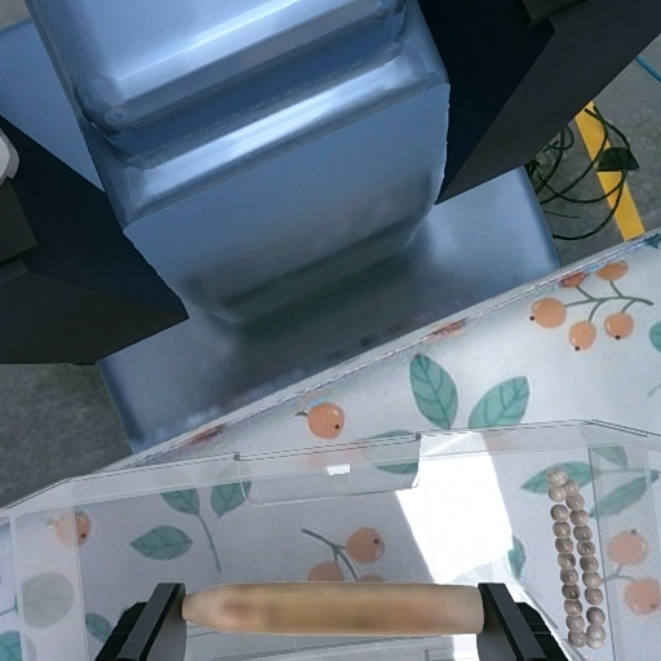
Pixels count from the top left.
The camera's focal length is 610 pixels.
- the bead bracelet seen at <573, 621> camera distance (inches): 8.9
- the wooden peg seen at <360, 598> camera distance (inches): 6.4
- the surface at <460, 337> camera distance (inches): 14.5
